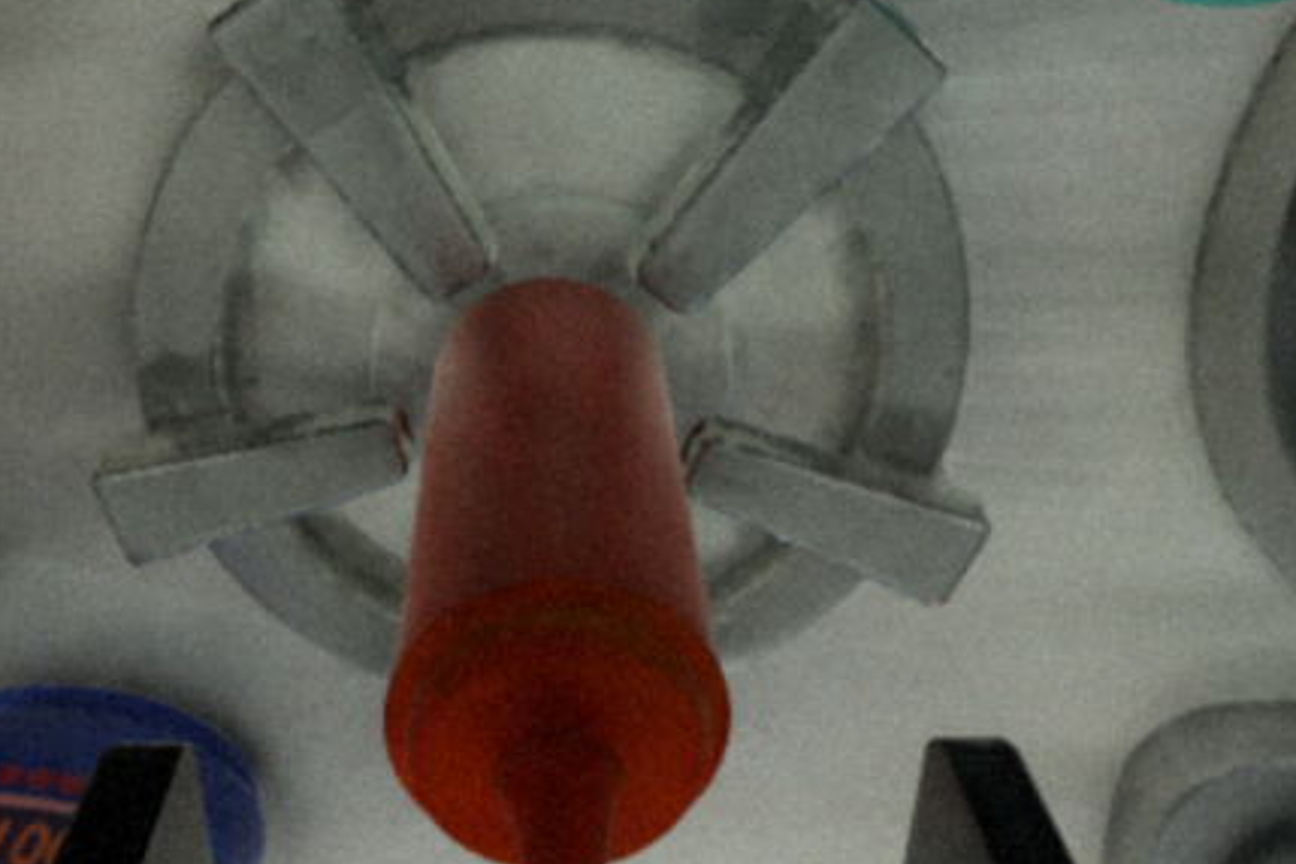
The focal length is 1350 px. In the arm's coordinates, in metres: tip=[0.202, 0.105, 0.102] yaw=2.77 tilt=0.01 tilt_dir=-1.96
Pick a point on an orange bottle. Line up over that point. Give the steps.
Orange bottle: pixel (530, 705)
Spot straight below the gripper: (544, 359)
Offset right in the picture: about -0.002 m
Offset up in the picture: about 0.003 m
Picture right, in the arm's axes = (cos(yaw), sin(yaw)) = (cos(2.77), sin(2.77)) = (-0.932, 0.363)
Picture up, in the arm's axes = (-sin(yaw), cos(yaw)) = (-0.363, -0.932)
Move = offset right * picture right + offset up * picture up = -0.002 * (-0.932, 0.363) + 0.003 * (-0.363, -0.932) = (0.001, -0.004) m
New position = tip + move = (0.202, 0.105) + (0.001, -0.004) = (0.203, 0.101) m
Length of the move = sqrt(0.001^2 + (-0.004)^2) = 0.004 m
Already lined up (within 0.02 m)? 0.004 < 0.02, so yes
